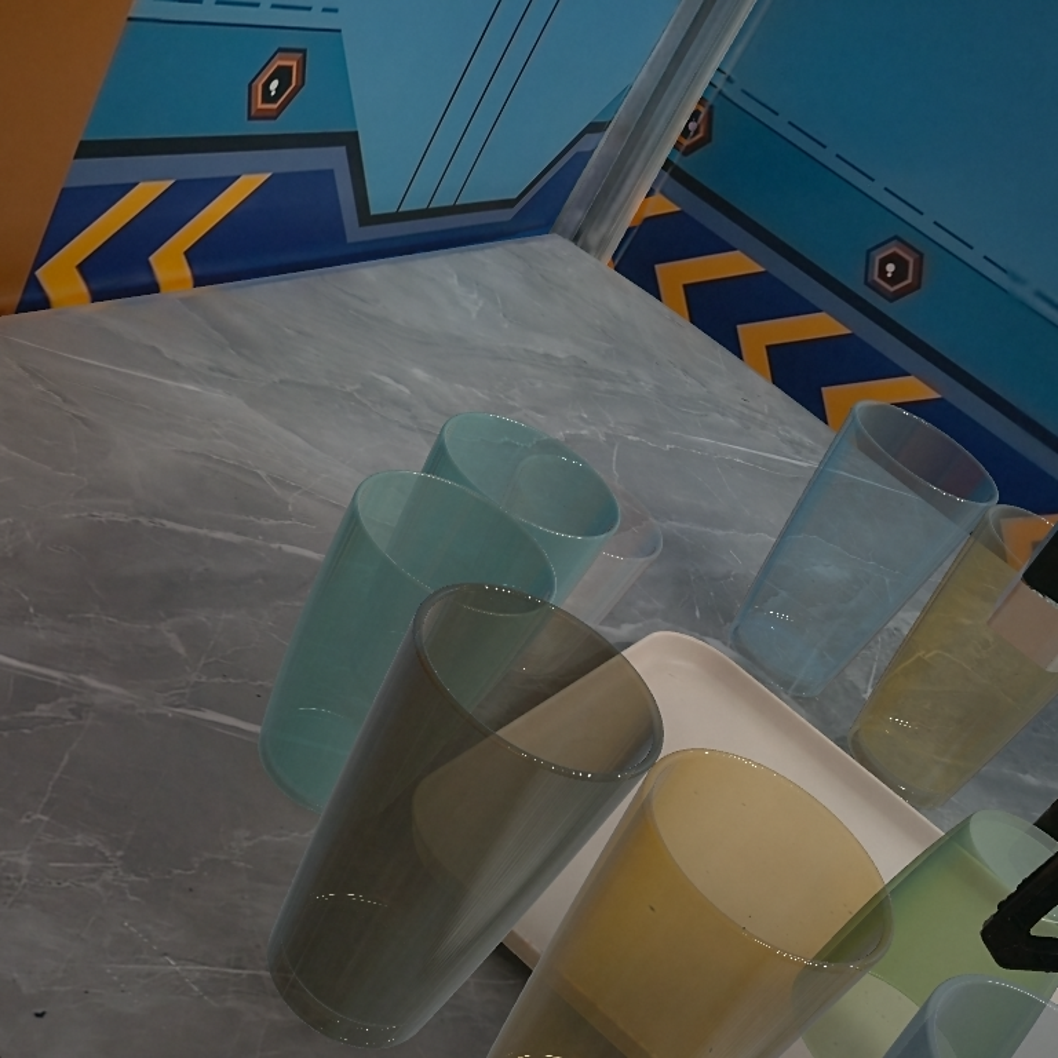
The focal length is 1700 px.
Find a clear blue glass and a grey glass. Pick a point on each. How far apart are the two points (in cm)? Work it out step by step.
Clear blue glass: at (790, 621), depth ≈ 85.2 cm
Grey glass: at (537, 704), depth ≈ 55.3 cm
Gap in the image plane ≈ 12.9 cm
Depth gap = 85.2 − 55.3 = 29.9 cm
Distance = √(gap in the image plane² + depth gap²) = √(12.9² + 29.9²) = 32.6 cm
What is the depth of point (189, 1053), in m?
0.513
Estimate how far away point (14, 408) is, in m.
0.745
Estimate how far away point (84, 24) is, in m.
0.754
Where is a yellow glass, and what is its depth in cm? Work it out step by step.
Location: (648, 969)
Opposite edges: (582, 885), (816, 1022)
Span in pixels = √((816 − 582)² + (1022 − 885)²) = 271 px
Physical span ≈ 7.7 cm
Depth = focal length × physical span ÷ span in pixels = 1700 × 7.7 ÷ 271 = 48.3 cm
